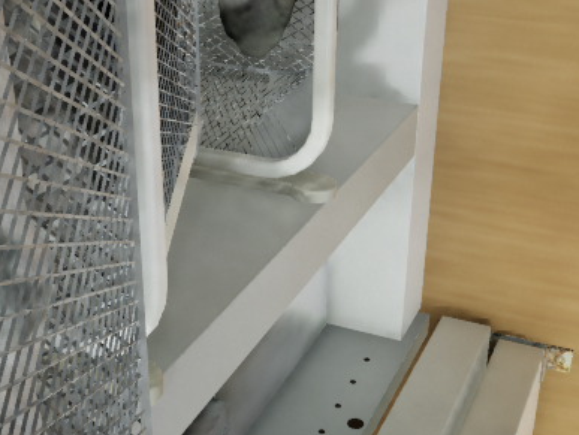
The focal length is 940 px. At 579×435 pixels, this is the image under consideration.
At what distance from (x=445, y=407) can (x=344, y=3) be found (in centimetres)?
29.1

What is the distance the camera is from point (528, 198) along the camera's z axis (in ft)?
2.364

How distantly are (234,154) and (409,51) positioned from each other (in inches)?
7.12

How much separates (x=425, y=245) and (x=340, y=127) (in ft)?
0.611

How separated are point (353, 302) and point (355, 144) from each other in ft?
0.641

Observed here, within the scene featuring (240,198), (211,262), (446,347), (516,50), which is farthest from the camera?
(446,347)

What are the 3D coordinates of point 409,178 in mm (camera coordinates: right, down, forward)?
(87, -28, 690)

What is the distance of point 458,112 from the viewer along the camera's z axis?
71.6 centimetres

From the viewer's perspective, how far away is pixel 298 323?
27.80 inches

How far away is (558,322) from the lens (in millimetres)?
752

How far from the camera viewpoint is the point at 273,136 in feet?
1.817

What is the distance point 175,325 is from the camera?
15.91 inches

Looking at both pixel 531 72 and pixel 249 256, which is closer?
pixel 249 256

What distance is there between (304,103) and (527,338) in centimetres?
32.0

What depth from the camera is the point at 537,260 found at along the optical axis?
29.06 inches

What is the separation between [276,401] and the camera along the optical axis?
68.5 cm

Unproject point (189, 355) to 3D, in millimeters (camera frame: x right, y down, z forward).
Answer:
(-41, 57, 390)

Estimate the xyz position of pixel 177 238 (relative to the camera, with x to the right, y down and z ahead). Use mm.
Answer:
(-57, 11, 477)

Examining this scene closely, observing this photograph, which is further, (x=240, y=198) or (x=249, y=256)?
(x=240, y=198)

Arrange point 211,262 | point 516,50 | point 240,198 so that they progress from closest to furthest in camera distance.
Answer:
point 211,262 → point 240,198 → point 516,50

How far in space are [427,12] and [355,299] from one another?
9.31 inches

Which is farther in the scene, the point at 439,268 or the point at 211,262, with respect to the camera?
the point at 439,268

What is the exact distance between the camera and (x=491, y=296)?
0.767 m
